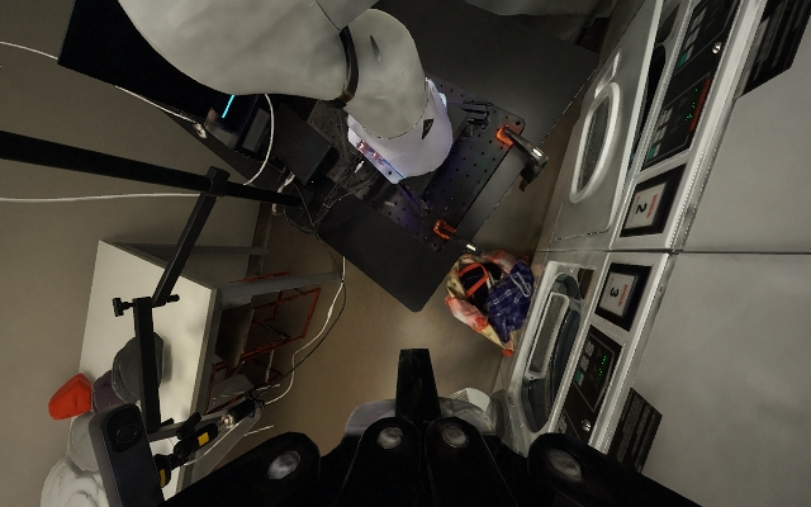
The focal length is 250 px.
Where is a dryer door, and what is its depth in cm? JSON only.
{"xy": [603, 148], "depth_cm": 67.8}
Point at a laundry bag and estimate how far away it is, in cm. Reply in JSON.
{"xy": [501, 255], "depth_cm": 138.2}
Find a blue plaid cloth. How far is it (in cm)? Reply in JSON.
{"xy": [501, 303], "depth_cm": 117.1}
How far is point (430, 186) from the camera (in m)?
0.523
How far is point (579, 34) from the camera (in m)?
0.982
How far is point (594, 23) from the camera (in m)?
1.264
